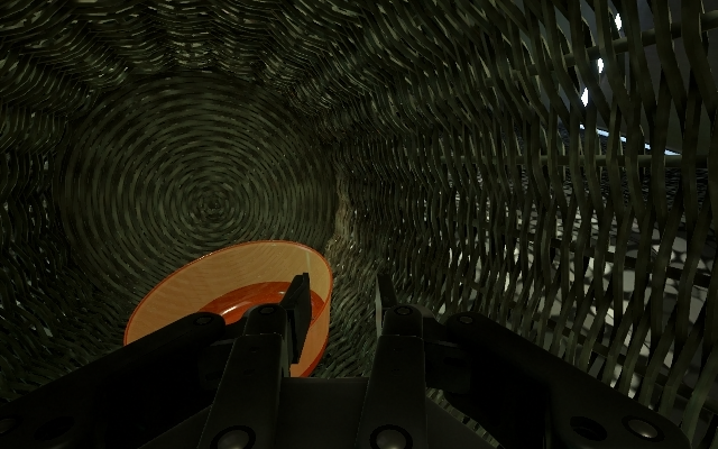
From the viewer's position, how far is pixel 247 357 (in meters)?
0.080

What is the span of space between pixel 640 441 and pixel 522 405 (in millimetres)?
29

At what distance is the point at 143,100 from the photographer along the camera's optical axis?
0.222 meters

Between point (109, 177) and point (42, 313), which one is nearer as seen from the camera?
point (42, 313)

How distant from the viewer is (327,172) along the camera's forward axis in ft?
0.904

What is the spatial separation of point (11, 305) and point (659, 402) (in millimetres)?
272

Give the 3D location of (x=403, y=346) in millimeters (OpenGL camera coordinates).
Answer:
(11, -29, -85)

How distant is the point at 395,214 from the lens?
21.4 centimetres

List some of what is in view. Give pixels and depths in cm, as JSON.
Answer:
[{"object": "wicker trash can", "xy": [196, 174], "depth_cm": 24.1}]

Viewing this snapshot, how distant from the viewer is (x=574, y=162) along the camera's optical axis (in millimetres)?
108

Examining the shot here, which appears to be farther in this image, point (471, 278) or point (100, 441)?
point (471, 278)

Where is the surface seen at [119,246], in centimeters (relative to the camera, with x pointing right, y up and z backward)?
(-15.9, -1.5, -23.7)

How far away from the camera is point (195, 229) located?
0.251 metres

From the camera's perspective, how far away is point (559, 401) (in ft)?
0.236

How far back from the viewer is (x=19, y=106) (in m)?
0.170

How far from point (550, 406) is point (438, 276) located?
10.6 cm

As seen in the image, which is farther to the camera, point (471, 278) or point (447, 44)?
point (471, 278)

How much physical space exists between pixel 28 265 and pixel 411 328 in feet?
0.702
